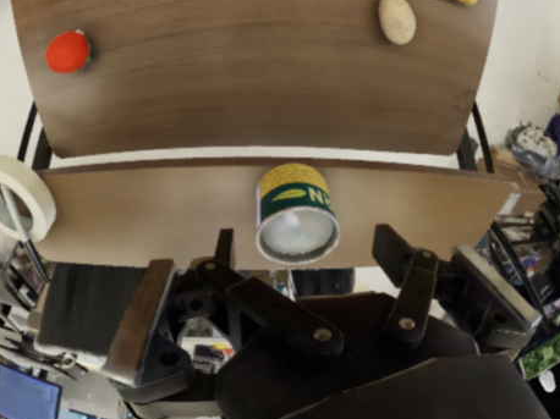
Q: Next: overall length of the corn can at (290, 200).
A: 8.3 cm
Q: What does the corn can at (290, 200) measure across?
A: 5.9 cm
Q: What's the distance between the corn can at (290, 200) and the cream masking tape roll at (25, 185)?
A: 25.2 cm
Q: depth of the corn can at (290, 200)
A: 19.5 cm
